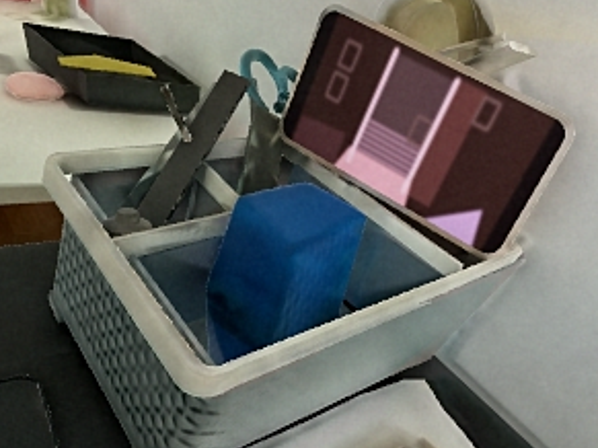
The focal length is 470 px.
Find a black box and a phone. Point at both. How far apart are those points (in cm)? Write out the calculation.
Black box: at (72, 62), depth ≈ 42.5 cm
Phone: at (422, 107), depth ≈ 27.1 cm
Difference across the image ≈ 31.5 cm
Depth difference = 42.5 - 27.1 = 15.4 cm
Total distance = sqrt(difference across the image^2 + depth difference^2) = sqrt(31.5^2 + 15.4^2) = 35.1 cm
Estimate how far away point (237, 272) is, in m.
0.21
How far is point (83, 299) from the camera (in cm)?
23.3
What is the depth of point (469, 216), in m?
0.27
